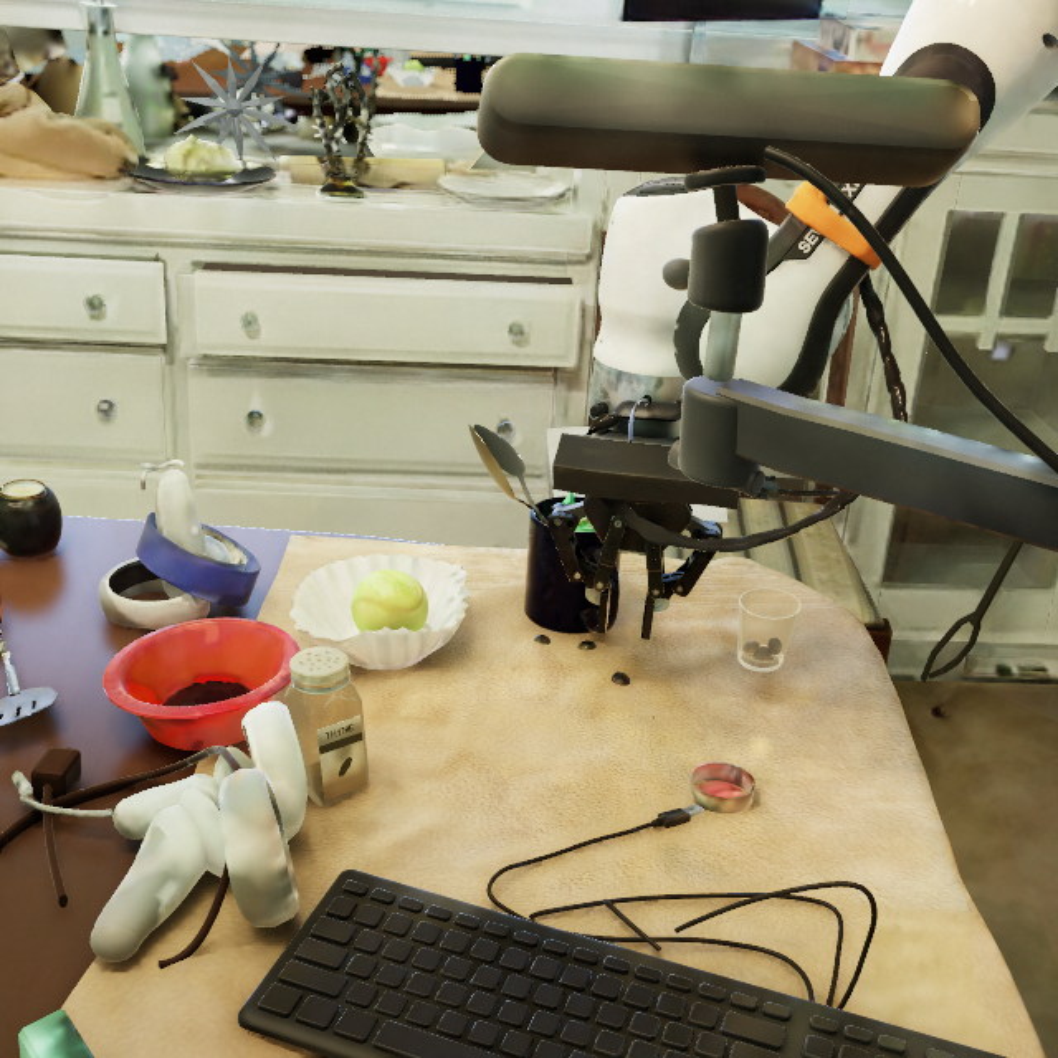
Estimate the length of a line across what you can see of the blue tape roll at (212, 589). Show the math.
Physical span ≈ 10.5 cm
Edge pixels: (140, 536), (256, 582)
Span in pixels = sqrt((256 - 140)^2 + (582 - 536)^2) = 125 px
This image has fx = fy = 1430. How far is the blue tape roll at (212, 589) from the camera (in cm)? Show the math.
Distance from the camera = focal length * physical span / span in pixels = 1430 * 10.5 / 125 = 120.1 cm
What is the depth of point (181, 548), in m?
1.183
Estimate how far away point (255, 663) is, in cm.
110.1
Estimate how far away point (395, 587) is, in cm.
116.0
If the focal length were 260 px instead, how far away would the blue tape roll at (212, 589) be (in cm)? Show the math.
Distance from the camera = focal length * physical span / span in pixels = 260 * 10.5 / 125 = 21.8 cm
